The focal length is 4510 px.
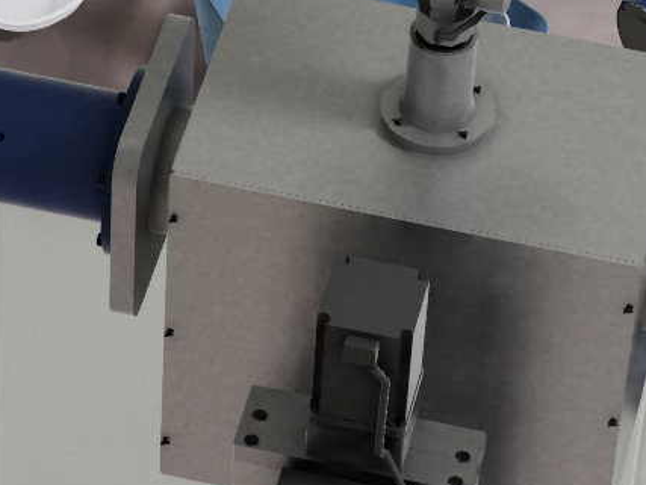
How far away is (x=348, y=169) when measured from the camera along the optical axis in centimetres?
263.0

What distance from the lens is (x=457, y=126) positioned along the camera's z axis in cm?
264.7

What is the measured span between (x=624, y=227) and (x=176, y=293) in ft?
0.910

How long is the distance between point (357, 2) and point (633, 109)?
18.4cm

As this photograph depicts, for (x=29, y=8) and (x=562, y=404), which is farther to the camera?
(x=29, y=8)

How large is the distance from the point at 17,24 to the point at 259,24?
2.210 feet

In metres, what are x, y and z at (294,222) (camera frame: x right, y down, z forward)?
(-0.017, -0.011, 2.626)

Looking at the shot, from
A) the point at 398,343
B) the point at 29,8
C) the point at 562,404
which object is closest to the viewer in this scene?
the point at 398,343

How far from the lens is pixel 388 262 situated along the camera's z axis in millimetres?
2631

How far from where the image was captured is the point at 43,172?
8.927 ft

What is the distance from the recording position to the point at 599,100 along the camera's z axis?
2681 mm

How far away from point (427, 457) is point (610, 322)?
0.443 ft

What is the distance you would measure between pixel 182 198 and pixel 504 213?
189 millimetres

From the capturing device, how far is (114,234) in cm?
269.6

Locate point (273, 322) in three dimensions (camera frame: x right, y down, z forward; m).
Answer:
(-0.030, 0.048, 2.690)

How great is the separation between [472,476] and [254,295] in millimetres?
187

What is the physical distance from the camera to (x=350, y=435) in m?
2.571

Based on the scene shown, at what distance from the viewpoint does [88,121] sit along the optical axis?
8.920 feet

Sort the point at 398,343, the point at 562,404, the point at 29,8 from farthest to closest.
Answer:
the point at 29,8, the point at 562,404, the point at 398,343

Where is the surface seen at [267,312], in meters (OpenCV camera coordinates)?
(-0.033, 0.041, 2.685)

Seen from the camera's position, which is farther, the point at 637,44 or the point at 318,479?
the point at 637,44

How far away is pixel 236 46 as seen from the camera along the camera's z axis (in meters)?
2.699

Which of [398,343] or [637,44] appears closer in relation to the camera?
[398,343]
